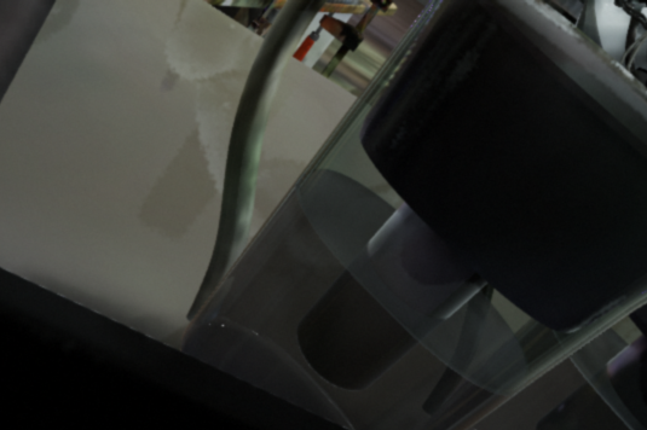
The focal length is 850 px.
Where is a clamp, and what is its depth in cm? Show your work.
Pixel: (354, 34)
Edge pixels: (325, 14), (360, 42)
Apparent size = √((360 - 325)² + (42 - 14)²) = 45 px
Real size ≈ 8.7 cm
Depth = focal length × real size / apparent size = 850 × 8.7 / 45 = 164.3 cm
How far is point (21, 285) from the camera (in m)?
0.296
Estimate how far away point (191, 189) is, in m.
0.612
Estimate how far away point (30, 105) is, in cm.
56.7
